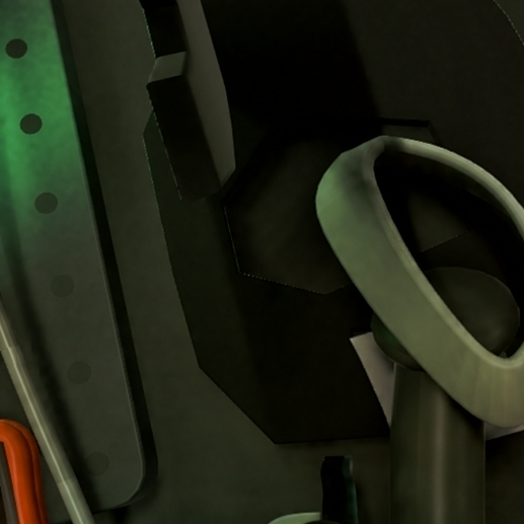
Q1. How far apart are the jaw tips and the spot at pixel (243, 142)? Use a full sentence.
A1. The spot at pixel (243, 142) sits 118 mm from the gripper's fingertips.

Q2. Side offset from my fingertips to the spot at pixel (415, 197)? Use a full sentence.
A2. Measured sideways from the fingers, the position of the spot at pixel (415, 197) is 3 mm to the left.

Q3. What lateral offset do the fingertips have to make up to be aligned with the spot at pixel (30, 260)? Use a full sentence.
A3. Laterally, the spot at pixel (30, 260) lies away from the gripper tips by 115 mm to the left.

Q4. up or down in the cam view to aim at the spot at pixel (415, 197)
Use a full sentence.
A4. Aiming the end effector at the spot at pixel (415, 197) requires, in the camera image, a move up.

